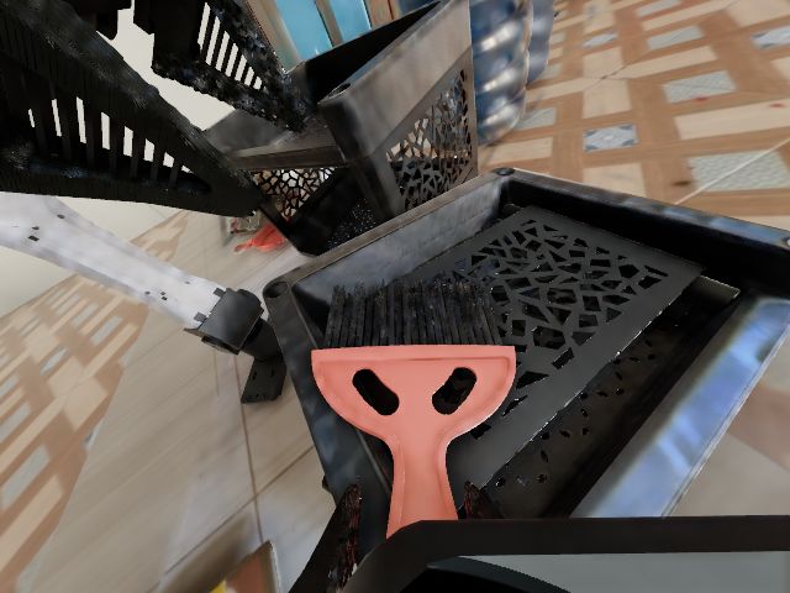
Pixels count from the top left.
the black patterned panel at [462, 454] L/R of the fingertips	right
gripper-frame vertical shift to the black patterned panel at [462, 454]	1.8 cm down
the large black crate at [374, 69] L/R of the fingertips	left
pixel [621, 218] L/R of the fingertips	right
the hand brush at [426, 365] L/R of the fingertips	right
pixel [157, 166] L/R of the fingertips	left
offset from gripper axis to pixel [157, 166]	8.5 cm left / 12.7 cm up
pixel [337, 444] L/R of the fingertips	left
